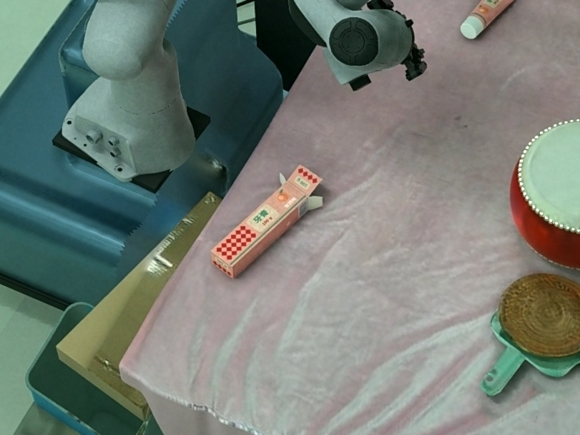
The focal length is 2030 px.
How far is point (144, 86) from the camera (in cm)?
313.2
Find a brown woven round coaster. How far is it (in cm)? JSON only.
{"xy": [555, 300], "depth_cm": 311.3}
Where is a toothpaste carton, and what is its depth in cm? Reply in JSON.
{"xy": [281, 217], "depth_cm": 320.1}
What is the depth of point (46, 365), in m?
3.566
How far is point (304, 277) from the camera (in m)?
3.177
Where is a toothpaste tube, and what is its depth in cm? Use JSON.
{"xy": [485, 16], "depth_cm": 342.6}
